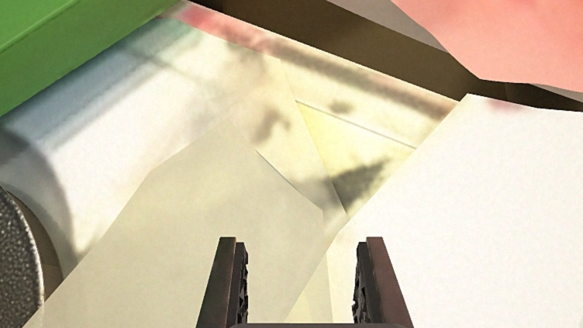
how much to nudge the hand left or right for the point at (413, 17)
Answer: 2.9 inches right.
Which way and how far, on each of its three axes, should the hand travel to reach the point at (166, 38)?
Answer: 2.4 inches left, 0.5 inches up and 7.8 inches forward.
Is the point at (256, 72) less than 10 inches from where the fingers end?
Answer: Yes.
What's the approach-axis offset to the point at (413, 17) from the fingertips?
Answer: 11.5 inches.
